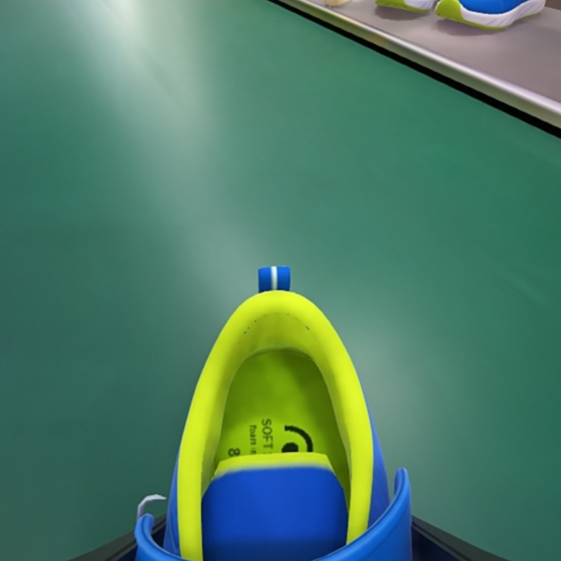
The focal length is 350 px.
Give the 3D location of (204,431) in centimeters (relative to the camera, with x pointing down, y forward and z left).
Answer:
(4.2, 9.9, 2.1)

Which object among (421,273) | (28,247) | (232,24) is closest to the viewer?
(421,273)

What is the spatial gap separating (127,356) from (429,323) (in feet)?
0.560

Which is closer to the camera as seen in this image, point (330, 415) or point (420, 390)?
point (330, 415)

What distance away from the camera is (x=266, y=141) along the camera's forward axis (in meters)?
0.330

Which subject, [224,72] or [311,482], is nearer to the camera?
[311,482]

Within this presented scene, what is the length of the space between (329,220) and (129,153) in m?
0.203

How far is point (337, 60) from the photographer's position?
1.468 ft

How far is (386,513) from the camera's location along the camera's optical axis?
0.070 meters

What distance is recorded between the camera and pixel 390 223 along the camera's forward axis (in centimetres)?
25.3

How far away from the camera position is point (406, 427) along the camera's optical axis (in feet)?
0.542

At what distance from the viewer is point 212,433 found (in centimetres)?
10.2

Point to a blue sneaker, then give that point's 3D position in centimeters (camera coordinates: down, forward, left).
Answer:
(485, 8), at (-31.4, 40.0, -23.7)

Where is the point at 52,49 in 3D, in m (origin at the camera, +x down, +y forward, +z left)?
(-0.340, 0.515, 0.335)

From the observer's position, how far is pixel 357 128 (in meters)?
0.338

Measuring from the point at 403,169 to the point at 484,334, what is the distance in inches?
6.30

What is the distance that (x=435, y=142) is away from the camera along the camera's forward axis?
0.317m

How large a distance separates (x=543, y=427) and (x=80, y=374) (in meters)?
0.233
